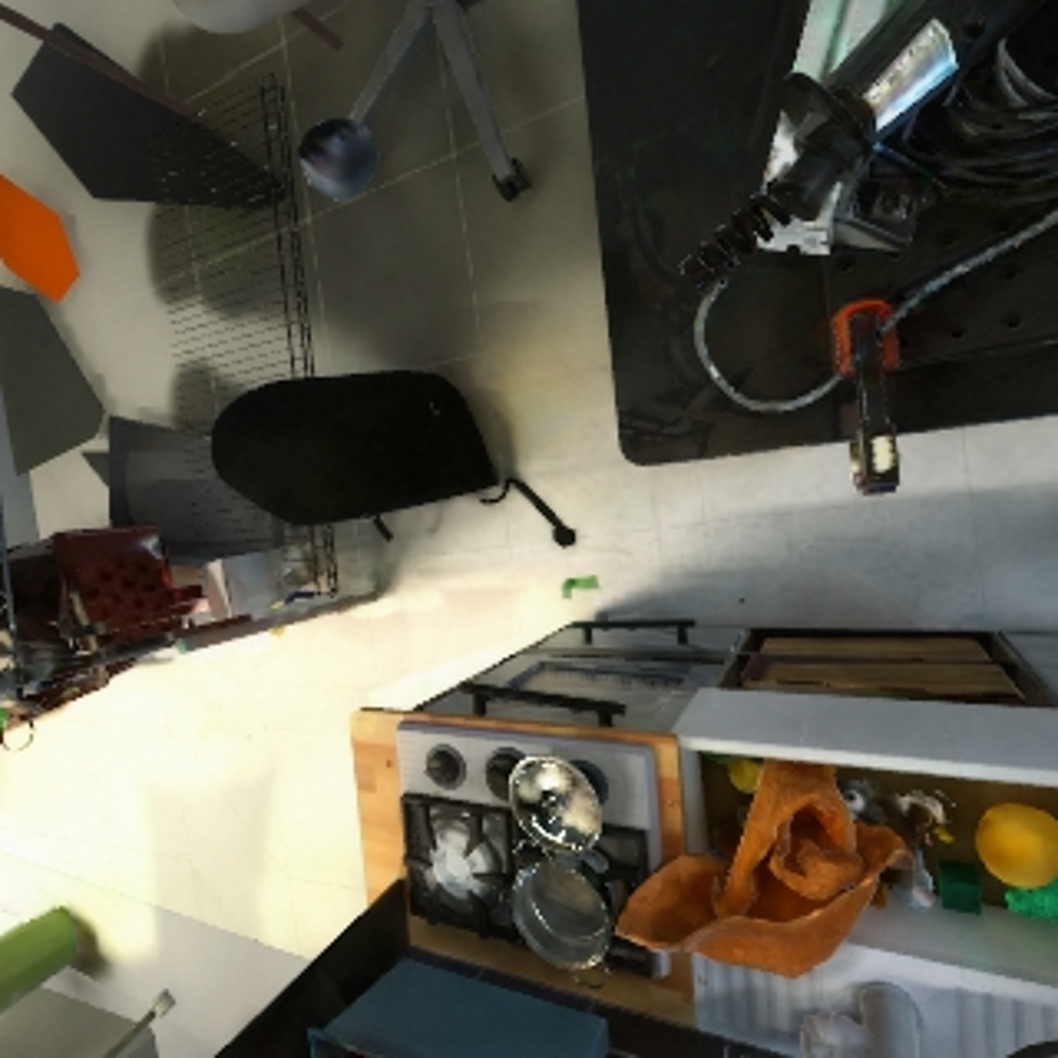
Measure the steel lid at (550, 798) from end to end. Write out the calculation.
Real size ≈ 10.0 cm
Edge pixels: (516, 764), (594, 842)
Size in the image = √((594 − 516)² + (842 − 764)²) = 110 px
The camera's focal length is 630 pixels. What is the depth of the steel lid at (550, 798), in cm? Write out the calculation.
Distance = focal length × real size / size in the image = 630 × 10.0 / 110 = 57.3 cm
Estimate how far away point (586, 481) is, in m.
1.217
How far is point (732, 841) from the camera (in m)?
0.629
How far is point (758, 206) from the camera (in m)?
0.331
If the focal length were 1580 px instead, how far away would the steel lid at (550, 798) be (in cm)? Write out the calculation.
Distance = focal length × real size / size in the image = 1580 × 10.0 / 110 = 143.6 cm
